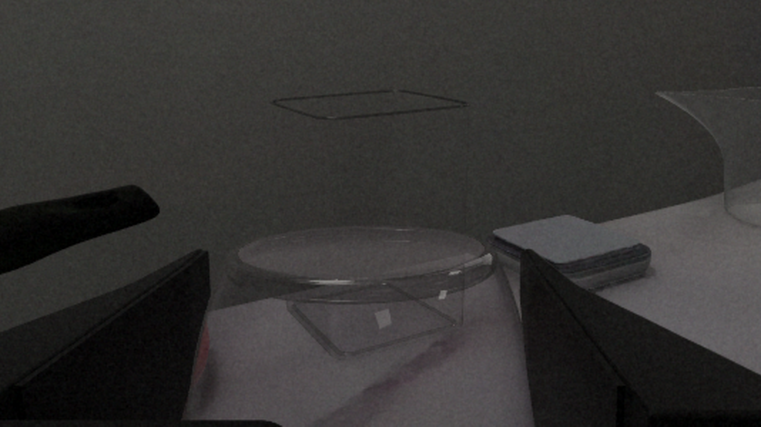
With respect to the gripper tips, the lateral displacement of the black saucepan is 12.5 centimeters to the left.
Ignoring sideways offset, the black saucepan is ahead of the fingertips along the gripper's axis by 10.4 centimeters.
